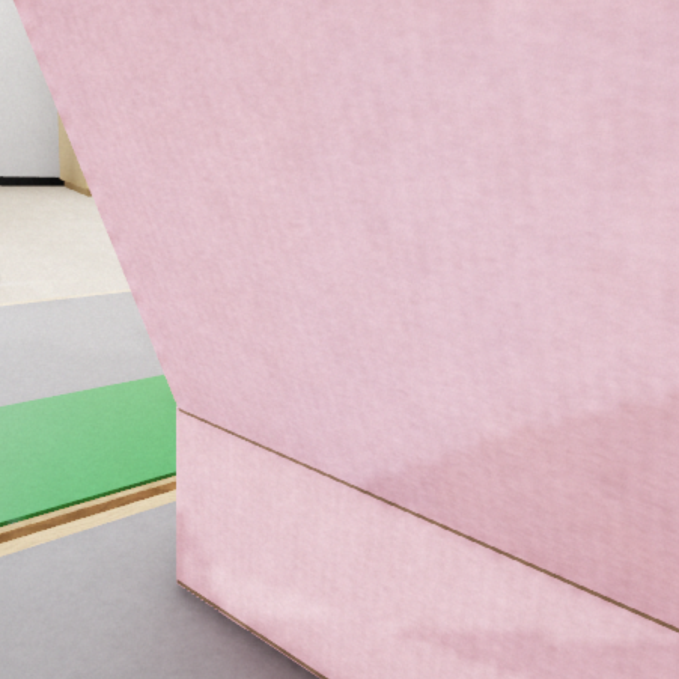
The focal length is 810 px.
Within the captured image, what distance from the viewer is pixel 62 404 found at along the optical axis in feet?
1.868

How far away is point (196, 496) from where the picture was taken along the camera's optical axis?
345 millimetres

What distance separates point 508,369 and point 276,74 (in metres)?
0.092

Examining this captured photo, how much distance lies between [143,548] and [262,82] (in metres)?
0.269

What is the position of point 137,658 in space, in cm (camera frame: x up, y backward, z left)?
(-12.6, -31.7, 8.0)

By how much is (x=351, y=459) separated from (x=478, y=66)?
0.149 meters

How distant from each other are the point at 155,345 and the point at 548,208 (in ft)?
0.649

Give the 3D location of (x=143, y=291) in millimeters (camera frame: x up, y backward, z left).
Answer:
(18, -304, 74)

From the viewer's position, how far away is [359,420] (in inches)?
10.07

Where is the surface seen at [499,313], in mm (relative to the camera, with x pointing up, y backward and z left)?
(6, -191, -38)

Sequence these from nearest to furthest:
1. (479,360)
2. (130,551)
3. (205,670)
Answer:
(479,360)
(205,670)
(130,551)

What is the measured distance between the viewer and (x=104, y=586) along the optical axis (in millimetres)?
363

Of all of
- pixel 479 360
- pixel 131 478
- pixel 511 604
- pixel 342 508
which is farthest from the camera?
pixel 131 478

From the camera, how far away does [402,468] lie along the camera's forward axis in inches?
10.03

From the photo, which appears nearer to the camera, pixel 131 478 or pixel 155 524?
pixel 155 524

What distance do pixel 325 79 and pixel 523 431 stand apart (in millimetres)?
100

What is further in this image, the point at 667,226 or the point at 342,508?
the point at 342,508

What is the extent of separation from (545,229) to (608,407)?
0.149 feet

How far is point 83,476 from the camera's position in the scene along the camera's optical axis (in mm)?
462

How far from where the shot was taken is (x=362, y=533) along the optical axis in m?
0.283

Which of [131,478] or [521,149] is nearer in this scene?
[521,149]

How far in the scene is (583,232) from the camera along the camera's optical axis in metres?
0.164

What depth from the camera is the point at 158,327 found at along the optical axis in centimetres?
31.2
